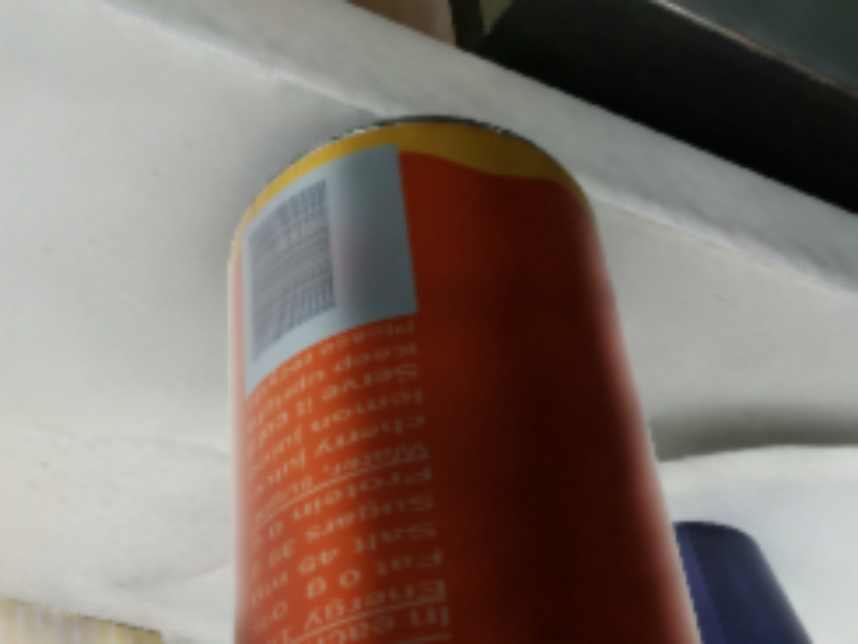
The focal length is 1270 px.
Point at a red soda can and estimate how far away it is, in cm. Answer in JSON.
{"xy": [418, 334], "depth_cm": 17.7}
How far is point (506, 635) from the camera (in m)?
0.150
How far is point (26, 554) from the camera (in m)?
0.325
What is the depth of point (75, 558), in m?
0.327
